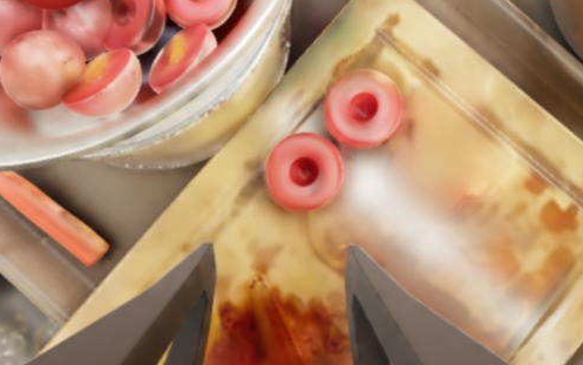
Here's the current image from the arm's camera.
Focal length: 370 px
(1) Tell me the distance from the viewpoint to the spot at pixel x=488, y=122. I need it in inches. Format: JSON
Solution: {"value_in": 7.2}
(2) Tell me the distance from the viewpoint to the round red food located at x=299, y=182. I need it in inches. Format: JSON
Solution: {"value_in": 6.6}
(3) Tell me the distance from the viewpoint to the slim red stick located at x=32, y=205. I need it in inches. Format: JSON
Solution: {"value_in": 7.5}
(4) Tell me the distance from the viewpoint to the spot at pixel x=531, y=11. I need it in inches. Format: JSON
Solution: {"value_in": 8.5}
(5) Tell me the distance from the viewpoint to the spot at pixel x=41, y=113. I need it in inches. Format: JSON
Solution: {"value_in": 6.3}
